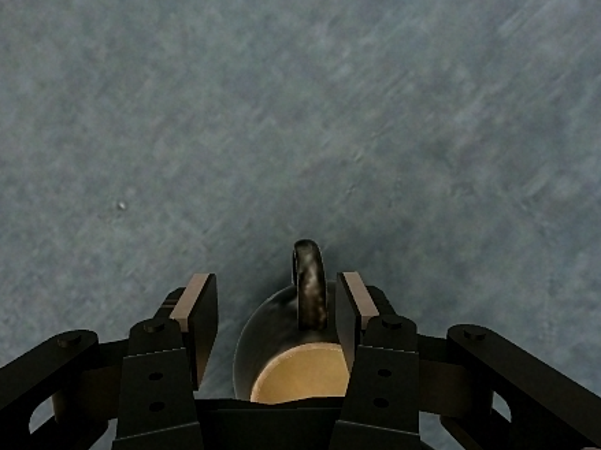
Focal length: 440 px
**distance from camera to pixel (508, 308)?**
9.6 in

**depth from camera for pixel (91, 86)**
9.5 in

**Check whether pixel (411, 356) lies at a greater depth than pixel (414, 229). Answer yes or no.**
no

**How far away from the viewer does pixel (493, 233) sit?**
9.5 in

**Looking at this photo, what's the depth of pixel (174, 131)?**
9.6 in

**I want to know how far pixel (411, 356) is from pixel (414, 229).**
6.4 in

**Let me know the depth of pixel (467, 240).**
9.5 in

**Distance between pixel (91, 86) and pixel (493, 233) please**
9.2 in

